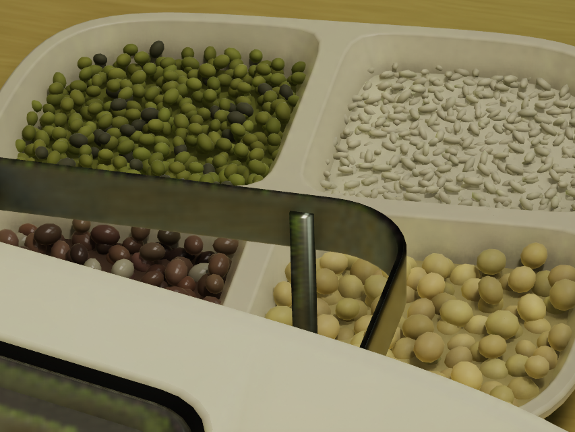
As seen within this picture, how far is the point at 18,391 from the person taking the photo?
1.054 ft

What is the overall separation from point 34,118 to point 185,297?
1.088 ft

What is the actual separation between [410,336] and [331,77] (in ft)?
0.33

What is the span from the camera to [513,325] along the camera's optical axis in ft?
1.90

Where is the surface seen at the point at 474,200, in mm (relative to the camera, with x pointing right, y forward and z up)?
(43, 625, 4)

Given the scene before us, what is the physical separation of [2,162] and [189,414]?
0.17 meters

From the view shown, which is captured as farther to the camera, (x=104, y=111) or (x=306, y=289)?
(x=104, y=111)

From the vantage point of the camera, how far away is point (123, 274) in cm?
60.5

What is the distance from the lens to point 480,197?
62.4cm

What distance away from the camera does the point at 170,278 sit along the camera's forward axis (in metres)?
0.60

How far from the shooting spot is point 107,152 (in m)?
0.64

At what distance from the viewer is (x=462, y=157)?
0.64 m

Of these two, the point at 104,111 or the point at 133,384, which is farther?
the point at 104,111

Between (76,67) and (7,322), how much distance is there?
0.36 m

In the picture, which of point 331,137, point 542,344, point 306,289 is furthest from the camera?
point 331,137

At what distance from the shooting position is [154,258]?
608mm

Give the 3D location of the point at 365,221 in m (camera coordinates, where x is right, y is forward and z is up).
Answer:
(0.013, 0.460, -0.001)
